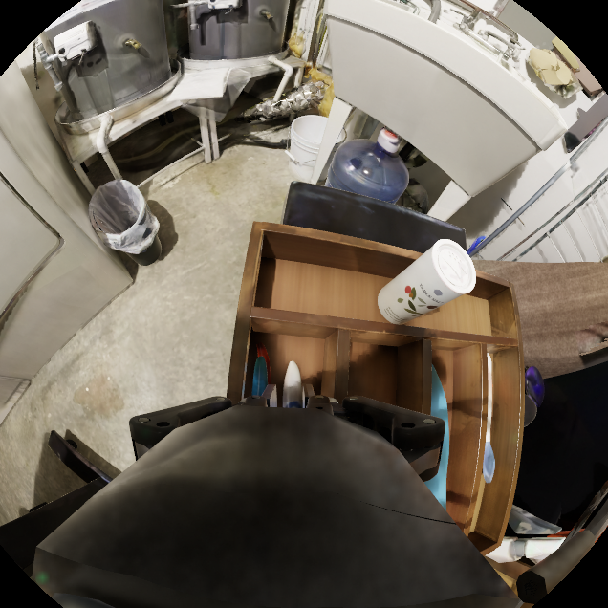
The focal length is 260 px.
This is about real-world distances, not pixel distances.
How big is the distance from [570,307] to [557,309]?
45mm

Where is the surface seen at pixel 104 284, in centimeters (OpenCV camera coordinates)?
(-69.3, -7.3, 72.1)

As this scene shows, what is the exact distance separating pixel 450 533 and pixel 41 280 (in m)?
0.882

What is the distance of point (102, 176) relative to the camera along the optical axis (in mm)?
979

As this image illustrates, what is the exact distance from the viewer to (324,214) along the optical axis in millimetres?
255

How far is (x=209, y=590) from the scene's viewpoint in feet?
0.028

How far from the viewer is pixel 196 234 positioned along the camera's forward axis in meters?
0.967

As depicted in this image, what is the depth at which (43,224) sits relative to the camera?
372 millimetres

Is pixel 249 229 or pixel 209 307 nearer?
pixel 209 307

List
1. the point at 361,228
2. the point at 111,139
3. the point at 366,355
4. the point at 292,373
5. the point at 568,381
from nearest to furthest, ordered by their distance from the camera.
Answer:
1. the point at 292,373
2. the point at 366,355
3. the point at 361,228
4. the point at 568,381
5. the point at 111,139

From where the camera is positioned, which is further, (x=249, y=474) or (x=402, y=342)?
(x=402, y=342)

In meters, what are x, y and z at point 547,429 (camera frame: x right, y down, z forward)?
(0.701, 0.351, 0.449)

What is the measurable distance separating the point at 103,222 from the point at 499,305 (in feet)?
3.585

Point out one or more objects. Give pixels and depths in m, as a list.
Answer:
- white can (444, 264): 0.157 m
- trash bin (130, 210): 0.844 m

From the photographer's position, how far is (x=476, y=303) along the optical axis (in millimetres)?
262

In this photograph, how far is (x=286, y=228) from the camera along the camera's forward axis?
0.196 m

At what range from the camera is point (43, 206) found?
0.342m

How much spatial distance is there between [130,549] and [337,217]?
0.899 feet
